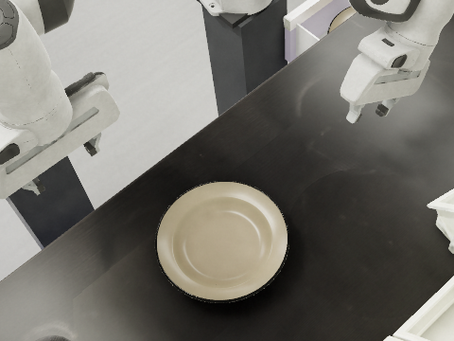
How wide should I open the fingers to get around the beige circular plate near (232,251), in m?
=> Approximately 0.228 meters
